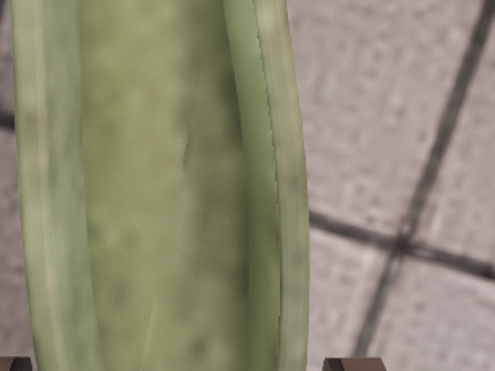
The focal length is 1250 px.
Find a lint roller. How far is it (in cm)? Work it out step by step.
Pixel: (222, 200)
Endpoints: (22, 247), (308, 233)
Apparent size = √((308 - 22)² + (247 - 233)²) = 286 px
Physical size ≈ 3.3 cm
Depth = focal length · physical size / apparent size = 1250 · 3.3 / 286 = 14.4 cm
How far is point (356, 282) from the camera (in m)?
0.215
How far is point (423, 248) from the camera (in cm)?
21.4
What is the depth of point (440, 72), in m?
0.206
